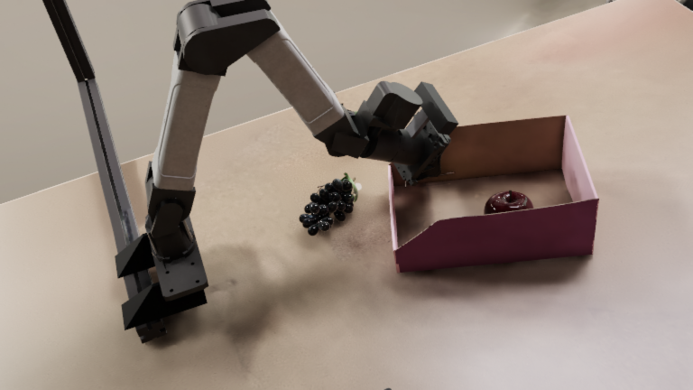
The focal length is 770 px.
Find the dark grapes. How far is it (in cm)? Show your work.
Location: (320, 218)
Edge pixels: (300, 221), (357, 188)
Size in pixels = √((357 - 300)² + (221 - 188)²) = 66 px
True size ≈ 11.5 cm
Distance = focal length × true size / size in pixels = 770 × 11.5 / 66 = 134.2 cm
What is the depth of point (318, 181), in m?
1.41
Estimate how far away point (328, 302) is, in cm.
119.4
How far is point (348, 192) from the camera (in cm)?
135.5
